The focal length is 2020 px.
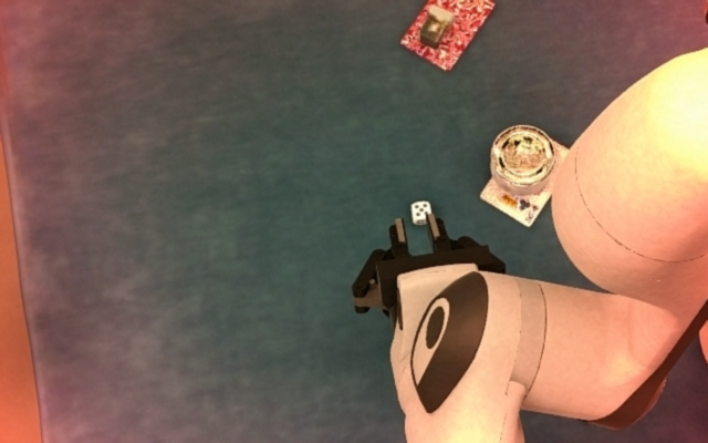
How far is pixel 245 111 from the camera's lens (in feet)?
6.326

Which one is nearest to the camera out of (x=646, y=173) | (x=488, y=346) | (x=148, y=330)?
(x=646, y=173)

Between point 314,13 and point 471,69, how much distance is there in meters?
0.163

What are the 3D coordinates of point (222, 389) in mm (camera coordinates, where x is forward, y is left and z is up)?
(1839, 119, -153)

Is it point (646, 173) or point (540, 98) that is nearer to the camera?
point (646, 173)

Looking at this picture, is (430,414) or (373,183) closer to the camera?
(430,414)

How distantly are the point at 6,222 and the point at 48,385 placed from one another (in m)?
0.852

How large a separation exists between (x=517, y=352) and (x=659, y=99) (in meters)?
0.317

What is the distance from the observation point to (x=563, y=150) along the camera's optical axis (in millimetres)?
1903

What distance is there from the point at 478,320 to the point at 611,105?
0.256 metres

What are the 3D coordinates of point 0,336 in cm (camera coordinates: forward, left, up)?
(261.1, 45.8, -14.8)

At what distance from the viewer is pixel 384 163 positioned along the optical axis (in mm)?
1907

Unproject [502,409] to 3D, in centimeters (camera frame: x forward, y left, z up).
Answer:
(145.8, -10.8, -13.6)

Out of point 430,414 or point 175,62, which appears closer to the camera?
point 430,414

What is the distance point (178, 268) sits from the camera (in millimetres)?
1878

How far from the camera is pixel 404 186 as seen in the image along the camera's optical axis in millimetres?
1899

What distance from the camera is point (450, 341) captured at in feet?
4.771

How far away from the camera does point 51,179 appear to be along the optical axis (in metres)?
1.909

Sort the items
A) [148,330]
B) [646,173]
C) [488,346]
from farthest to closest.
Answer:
[148,330] → [488,346] → [646,173]

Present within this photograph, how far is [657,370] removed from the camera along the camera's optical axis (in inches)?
57.29

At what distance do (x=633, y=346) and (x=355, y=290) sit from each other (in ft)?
0.991

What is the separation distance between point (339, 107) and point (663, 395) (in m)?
0.409

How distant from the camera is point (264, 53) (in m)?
1.947
